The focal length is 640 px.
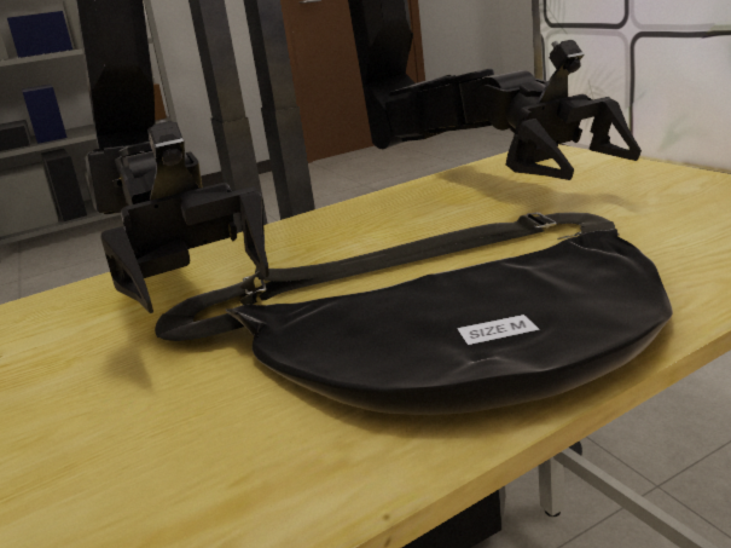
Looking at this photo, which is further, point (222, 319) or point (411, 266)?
point (411, 266)

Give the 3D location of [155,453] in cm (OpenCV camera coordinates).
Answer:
(-15.2, 12.8, 47.1)

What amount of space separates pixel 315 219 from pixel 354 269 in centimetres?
20.4

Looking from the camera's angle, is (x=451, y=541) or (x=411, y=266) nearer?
(x=411, y=266)

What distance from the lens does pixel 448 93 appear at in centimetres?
90.3

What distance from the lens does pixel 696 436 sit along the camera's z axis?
4.888 ft

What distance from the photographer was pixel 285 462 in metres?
0.45

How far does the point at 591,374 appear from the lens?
0.47 metres

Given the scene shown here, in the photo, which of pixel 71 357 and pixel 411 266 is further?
pixel 411 266

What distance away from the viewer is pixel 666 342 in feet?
1.70

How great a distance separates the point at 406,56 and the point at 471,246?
0.50 m

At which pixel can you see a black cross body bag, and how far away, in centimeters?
[427, 324], 55.0 centimeters

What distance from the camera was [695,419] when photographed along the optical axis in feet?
5.05

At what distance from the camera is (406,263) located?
708 millimetres

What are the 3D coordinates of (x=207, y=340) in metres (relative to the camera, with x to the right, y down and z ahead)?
(-0.151, 0.062, 0.612)

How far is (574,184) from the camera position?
891 mm

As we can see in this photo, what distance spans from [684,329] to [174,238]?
45.9cm

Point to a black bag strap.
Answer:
(489, 234)

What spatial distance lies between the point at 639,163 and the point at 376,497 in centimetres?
73.0
